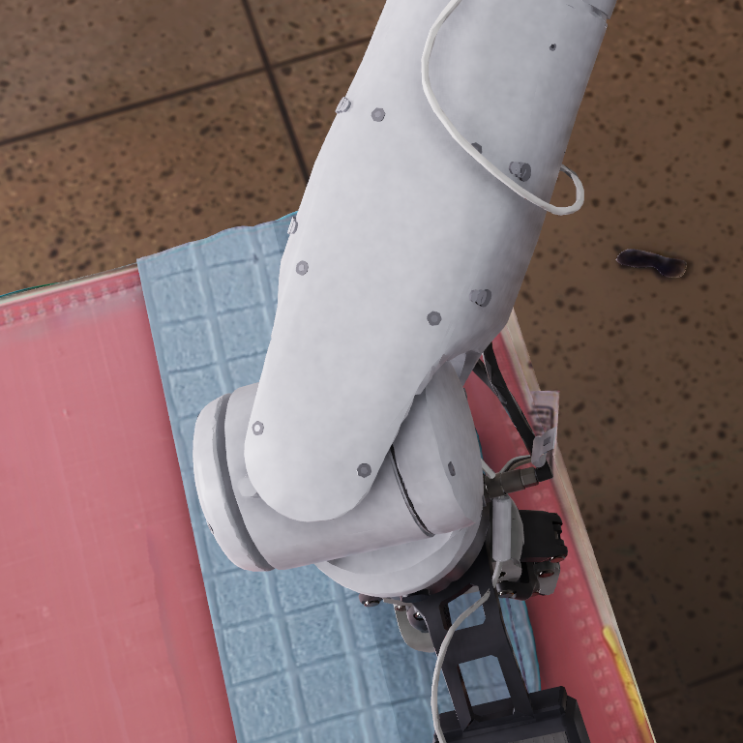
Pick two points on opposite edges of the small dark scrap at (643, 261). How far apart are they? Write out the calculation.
Actual size ≈ 7.5 cm
Edges: (619, 255), (684, 271)
Size in pixels = sqrt((684 - 619)^2 + (271 - 255)^2) = 67 px
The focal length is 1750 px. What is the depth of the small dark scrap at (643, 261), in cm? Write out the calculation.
Distance from the camera = focal length * actual size / size in pixels = 1750 * 7.5 / 67 = 195.9 cm
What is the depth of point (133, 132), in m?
2.006
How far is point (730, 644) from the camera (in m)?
1.775
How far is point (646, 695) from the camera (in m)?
1.753
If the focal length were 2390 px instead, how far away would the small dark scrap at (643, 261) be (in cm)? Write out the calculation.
Distance from the camera = focal length * actual size / size in pixels = 2390 * 7.5 / 67 = 267.5 cm
